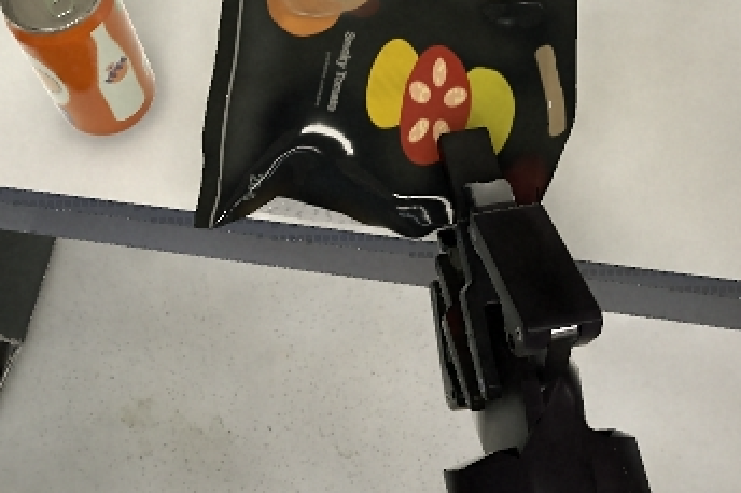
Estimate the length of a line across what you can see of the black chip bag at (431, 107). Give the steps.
Real size ≈ 15.7 cm
Opposite edges: (209, 93), (575, 116)
Size in the image = √((575 - 209)² + (116 - 93)²) = 367 px
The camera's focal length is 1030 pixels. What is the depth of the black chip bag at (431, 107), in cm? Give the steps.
Depth = focal length · real size / size in the image = 1030 · 15.7 / 367 = 44.1 cm
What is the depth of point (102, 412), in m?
1.182
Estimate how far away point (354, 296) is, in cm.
120.2
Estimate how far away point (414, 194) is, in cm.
41.8
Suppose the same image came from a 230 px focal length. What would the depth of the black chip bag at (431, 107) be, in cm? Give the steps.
Depth = focal length · real size / size in the image = 230 · 15.7 / 367 = 9.8 cm
